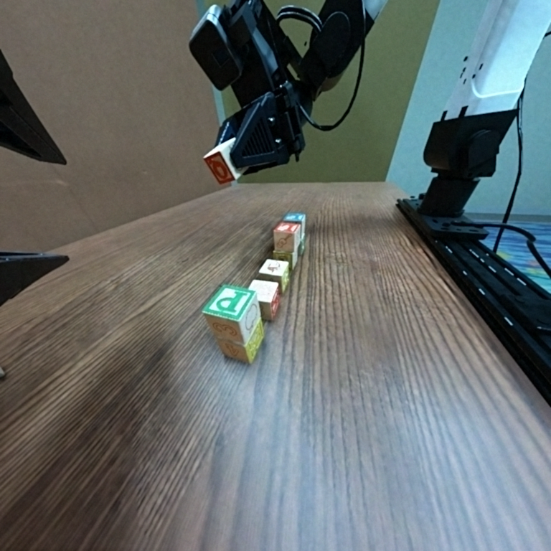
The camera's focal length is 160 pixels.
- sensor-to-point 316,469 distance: 95 millimeters
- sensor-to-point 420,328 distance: 163 millimeters
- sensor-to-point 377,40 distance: 550 millimeters
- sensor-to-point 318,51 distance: 196 millimeters
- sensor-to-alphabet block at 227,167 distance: 174 millimeters
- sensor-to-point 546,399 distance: 113 millimeters
